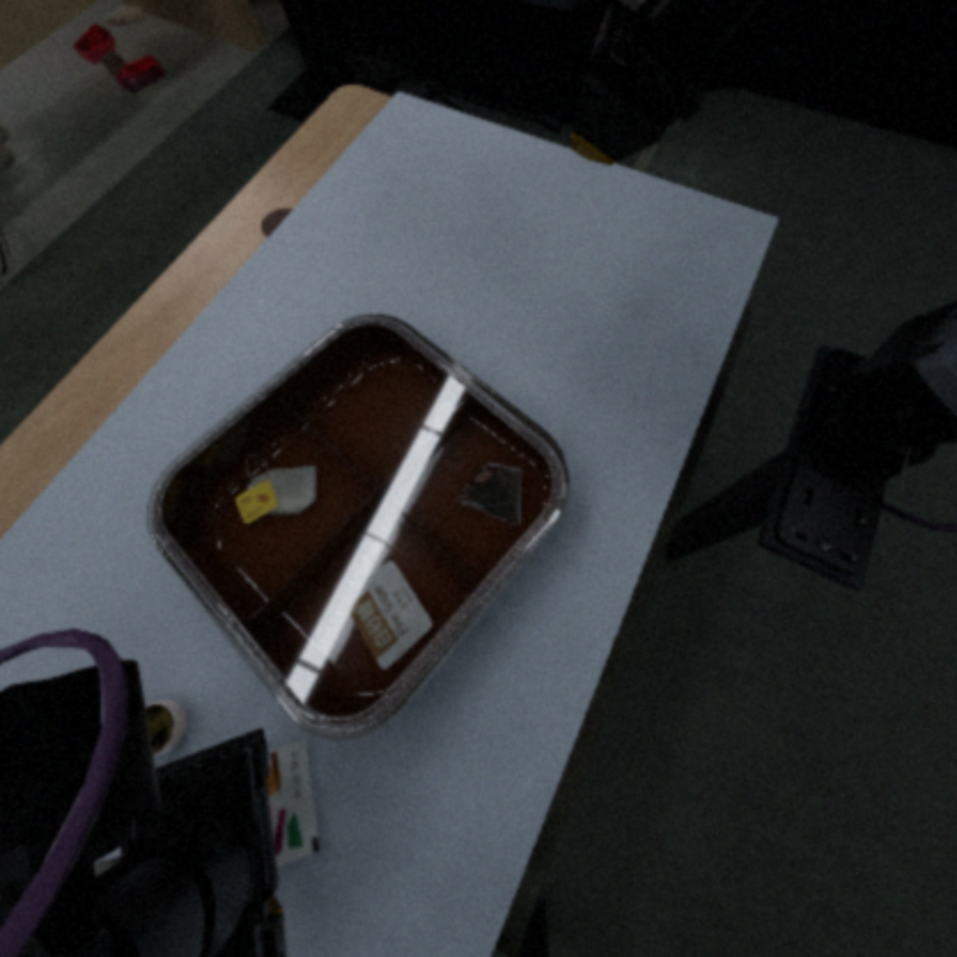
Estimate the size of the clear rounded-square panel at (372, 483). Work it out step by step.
Actual size ≈ 25.3 cm
Edges: (233, 646), (467, 372)
Apparent size = √((467 − 233)² + (646 − 372)²) = 360 px
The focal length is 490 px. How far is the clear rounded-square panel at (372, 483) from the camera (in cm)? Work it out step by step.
Distance from the camera = focal length × actual size / apparent size = 490 × 25.3 / 360 = 34.4 cm
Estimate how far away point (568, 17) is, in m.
1.199
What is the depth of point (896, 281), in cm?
121.8
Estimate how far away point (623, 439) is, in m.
0.451
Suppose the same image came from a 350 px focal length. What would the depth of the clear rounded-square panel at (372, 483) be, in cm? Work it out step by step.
Distance from the camera = focal length × actual size / apparent size = 350 × 25.3 / 360 = 24.6 cm
